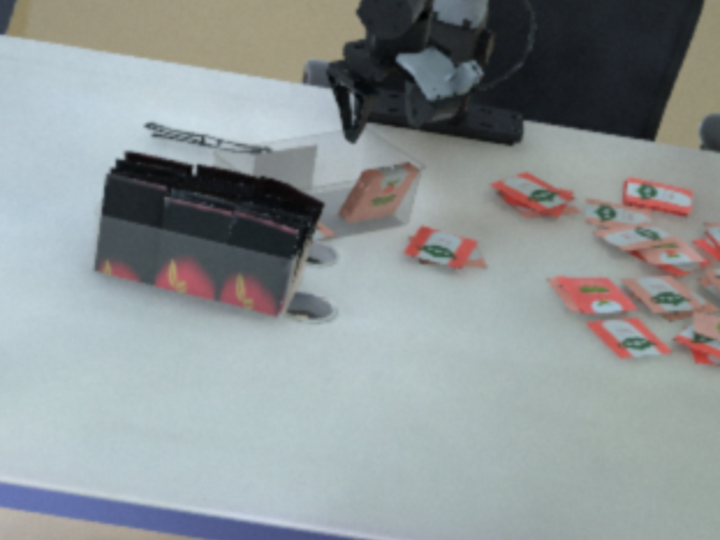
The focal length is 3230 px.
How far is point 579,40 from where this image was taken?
4.328m

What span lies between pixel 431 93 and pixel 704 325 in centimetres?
38.0

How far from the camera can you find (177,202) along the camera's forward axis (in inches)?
127.56

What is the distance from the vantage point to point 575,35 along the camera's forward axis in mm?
4327

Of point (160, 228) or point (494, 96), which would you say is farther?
point (494, 96)

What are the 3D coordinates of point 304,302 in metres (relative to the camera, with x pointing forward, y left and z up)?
(3.336, 0.057, -0.034)

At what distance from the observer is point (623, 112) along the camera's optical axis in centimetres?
434.7

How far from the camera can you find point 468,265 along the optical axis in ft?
11.321

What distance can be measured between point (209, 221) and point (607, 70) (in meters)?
1.214

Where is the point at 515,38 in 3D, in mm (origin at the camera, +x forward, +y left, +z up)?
(4333, -208, 311)

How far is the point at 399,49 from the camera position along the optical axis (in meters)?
3.361

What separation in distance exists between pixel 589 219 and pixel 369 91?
0.374 m

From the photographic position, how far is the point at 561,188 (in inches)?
143.64

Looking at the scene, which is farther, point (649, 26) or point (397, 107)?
point (649, 26)

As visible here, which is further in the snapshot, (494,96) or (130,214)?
(494,96)

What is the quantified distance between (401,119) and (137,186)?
22.04 inches

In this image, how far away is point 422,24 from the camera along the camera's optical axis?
3355 mm
